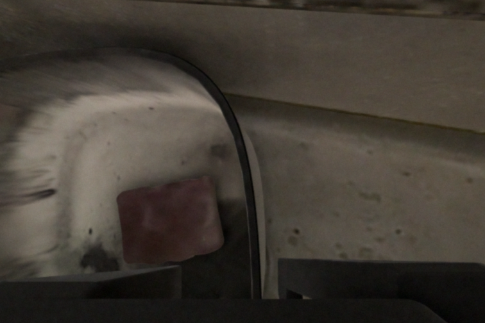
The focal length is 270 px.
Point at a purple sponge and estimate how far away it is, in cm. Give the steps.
Position in the image: (165, 229)
Endpoints: (121, 230), (218, 214)
Size in the image = sqrt((218 - 121)**2 + (230 - 214)**2) = 98 px
Real size ~ 9.1 cm
Distance from the camera = focal length * real size / size in the image = 270 * 9.1 / 98 = 25.1 cm
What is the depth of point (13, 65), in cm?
15.8
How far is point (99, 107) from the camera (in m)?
0.252
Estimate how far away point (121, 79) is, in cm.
18.2
